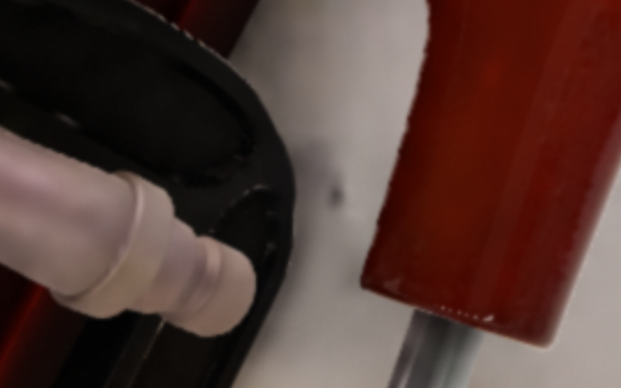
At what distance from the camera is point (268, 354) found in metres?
0.243

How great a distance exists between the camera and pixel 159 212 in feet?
0.392

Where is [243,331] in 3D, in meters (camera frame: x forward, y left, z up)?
(0.238, 0.019, -0.040)

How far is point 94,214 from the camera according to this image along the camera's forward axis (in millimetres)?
114

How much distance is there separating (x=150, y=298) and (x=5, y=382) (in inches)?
5.86

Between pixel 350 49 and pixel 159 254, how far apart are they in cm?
16.1

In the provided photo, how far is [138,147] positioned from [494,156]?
0.412ft

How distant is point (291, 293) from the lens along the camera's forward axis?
24.6 cm

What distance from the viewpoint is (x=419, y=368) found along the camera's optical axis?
0.338 feet

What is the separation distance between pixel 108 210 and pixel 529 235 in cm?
5.7

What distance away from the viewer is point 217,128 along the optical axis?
0.220 meters

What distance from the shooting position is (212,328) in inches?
5.17

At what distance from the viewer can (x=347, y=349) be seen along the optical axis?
234mm

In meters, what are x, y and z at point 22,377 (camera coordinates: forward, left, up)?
(0.254, 0.087, -0.057)
